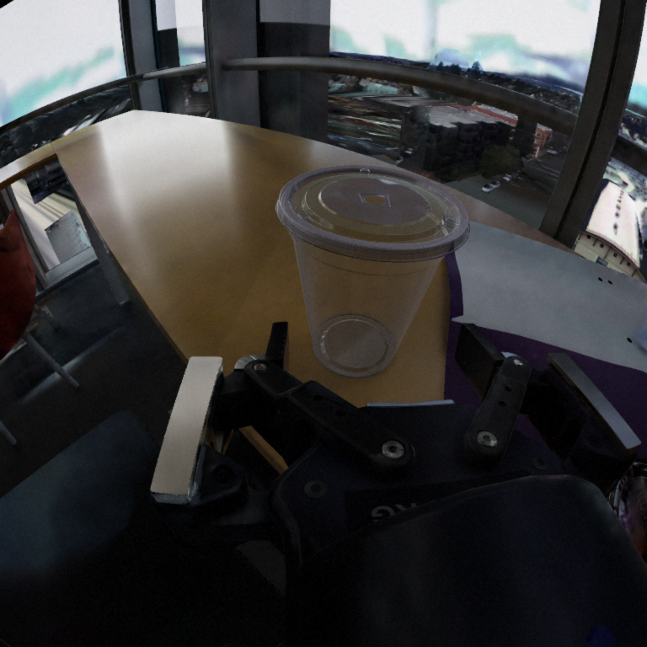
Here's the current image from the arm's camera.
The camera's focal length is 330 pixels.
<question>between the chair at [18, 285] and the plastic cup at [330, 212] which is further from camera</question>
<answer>Probably the chair.</answer>
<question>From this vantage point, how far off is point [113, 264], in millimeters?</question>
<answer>It's about 1540 millimeters away.</answer>
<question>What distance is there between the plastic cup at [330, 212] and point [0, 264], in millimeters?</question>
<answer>~978 millimeters</answer>
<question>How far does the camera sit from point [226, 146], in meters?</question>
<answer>The camera is 0.602 meters from point [226, 146].</answer>
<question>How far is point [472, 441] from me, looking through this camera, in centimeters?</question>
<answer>The camera is 7.4 centimeters from point [472, 441].</answer>
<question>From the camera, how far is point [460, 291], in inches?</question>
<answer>10.8 inches from the camera.</answer>
